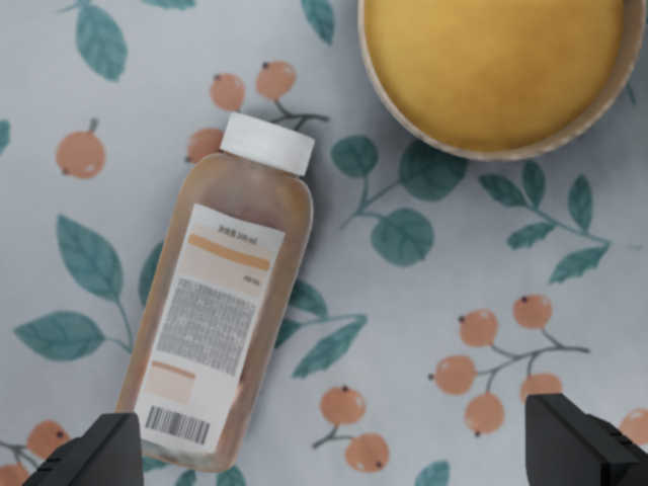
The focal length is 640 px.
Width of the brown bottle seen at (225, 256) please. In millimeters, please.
61 mm
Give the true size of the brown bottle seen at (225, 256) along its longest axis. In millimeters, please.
145 mm
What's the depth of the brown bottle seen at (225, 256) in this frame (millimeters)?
284 mm
